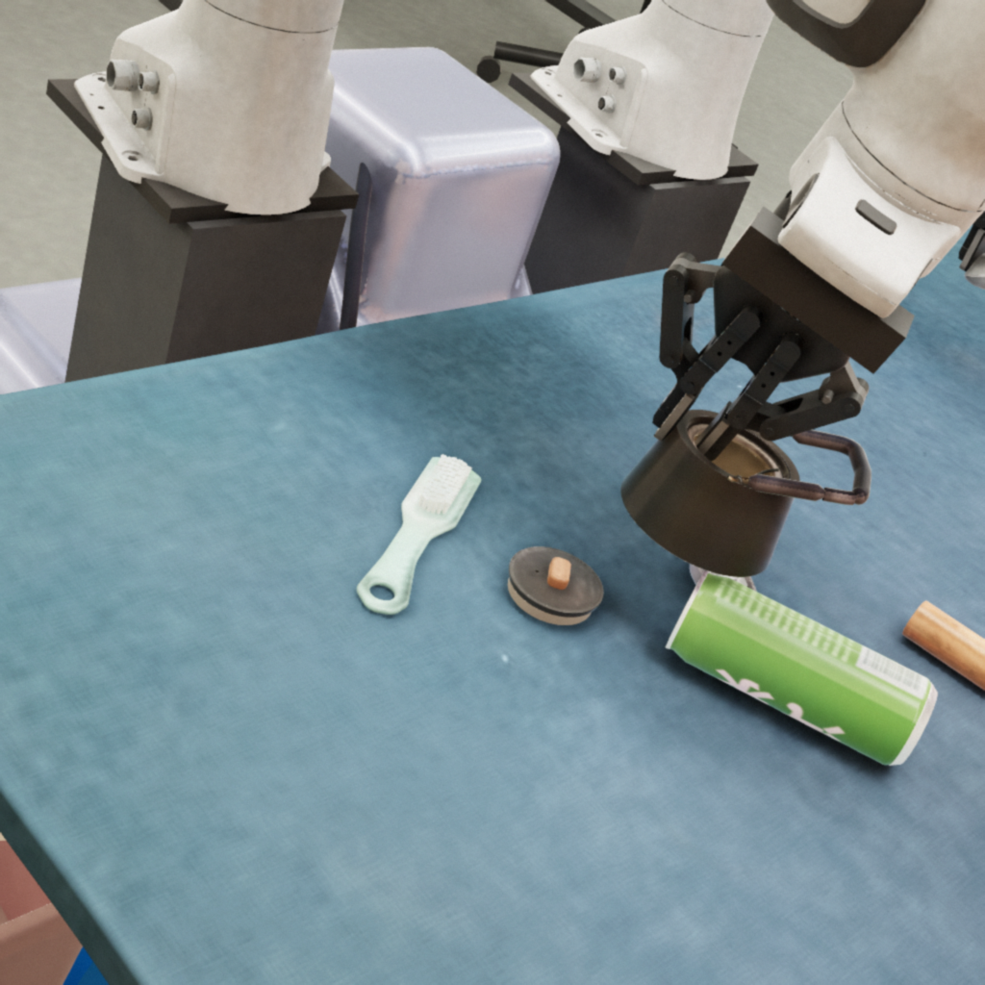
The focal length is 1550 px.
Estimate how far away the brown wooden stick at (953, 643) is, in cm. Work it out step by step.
Real size ≈ 2.6 cm
Opposite edges: (942, 661), (965, 627)
Size in pixels = √((965 - 942)² + (661 - 627)²) = 41 px
Distance = focal length × real size / size in pixels = 1550 × 2.6 / 41 = 98.3 cm
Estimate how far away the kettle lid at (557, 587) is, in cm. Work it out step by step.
Real size ≈ 5.6 cm
Opposite edges: (510, 564), (596, 607)
Size in pixels = √((596 - 510)² + (607 - 564)²) = 96 px
Distance = focal length × real size / size in pixels = 1550 × 5.6 / 96 = 90.4 cm
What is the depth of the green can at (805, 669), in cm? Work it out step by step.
Real size ≈ 14.6 cm
Opposite edges: (685, 607), (923, 730)
Size in pixels = √((923 - 685)² + (730 - 607)²) = 268 px
Distance = focal length × real size / size in pixels = 1550 × 14.6 / 268 = 84.4 cm
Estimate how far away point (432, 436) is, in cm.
101.6
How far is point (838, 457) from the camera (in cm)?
115.4
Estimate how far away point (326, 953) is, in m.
0.673
